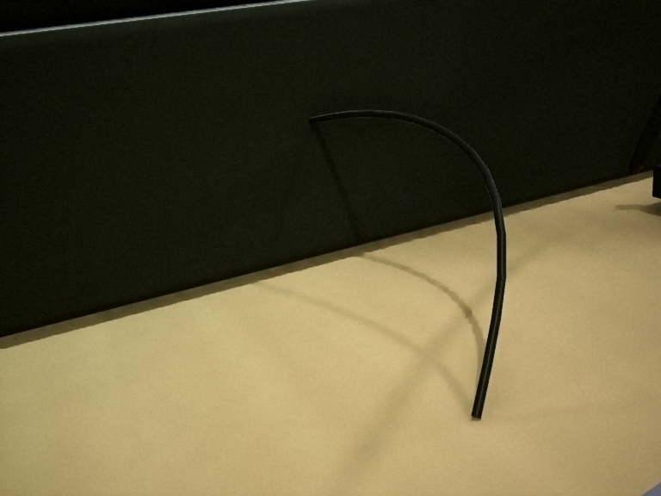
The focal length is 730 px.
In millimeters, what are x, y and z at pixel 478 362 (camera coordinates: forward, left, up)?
(193, -39, -30)

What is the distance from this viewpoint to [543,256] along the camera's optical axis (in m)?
0.257

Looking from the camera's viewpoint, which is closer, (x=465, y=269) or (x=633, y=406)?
(x=633, y=406)

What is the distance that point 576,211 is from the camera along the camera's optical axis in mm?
299

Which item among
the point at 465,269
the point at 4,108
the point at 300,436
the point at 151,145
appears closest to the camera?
the point at 300,436

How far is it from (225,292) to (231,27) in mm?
90

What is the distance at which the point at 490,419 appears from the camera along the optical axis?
0.168m

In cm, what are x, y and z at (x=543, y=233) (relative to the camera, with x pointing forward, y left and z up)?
(27.8, -8.1, 0.5)

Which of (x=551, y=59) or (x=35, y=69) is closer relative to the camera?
(x=35, y=69)

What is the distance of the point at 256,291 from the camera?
0.837 ft

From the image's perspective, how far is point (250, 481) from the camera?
156 mm

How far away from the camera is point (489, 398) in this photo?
17.6 centimetres

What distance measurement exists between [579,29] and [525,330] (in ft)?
0.475

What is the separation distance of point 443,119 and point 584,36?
71 millimetres

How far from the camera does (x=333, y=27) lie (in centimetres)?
24.7

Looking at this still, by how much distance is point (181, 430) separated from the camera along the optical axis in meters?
0.177
